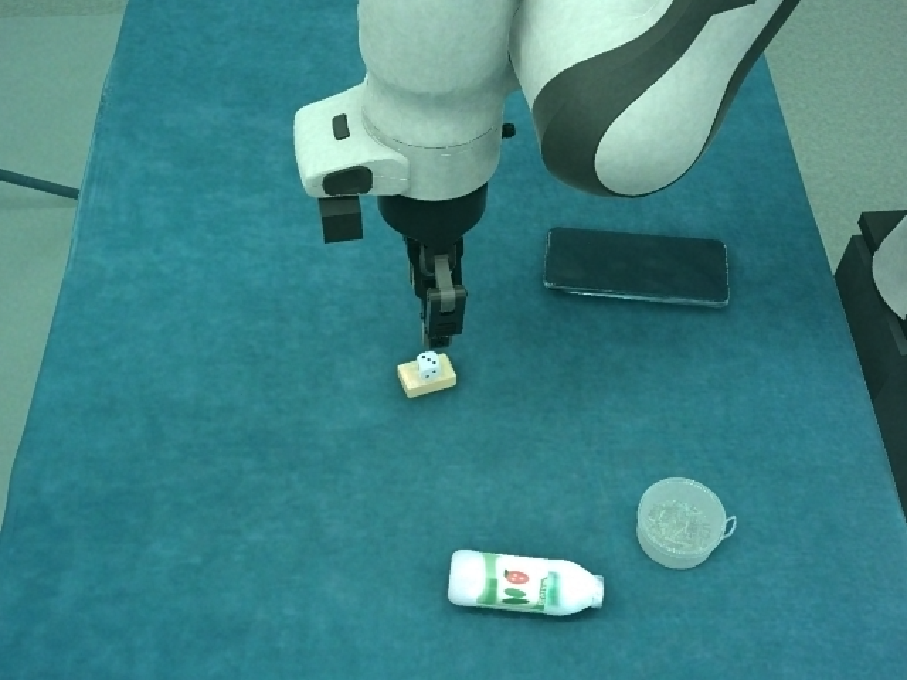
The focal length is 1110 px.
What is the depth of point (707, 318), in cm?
97.5
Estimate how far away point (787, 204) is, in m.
1.061
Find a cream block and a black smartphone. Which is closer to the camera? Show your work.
Cream block: pixel (414, 388), depth ~ 90.7 cm
Black smartphone: pixel (591, 251), depth ~ 100.7 cm
Comparison: 90.7 < 100.7
Answer: cream block
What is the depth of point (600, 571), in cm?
82.7
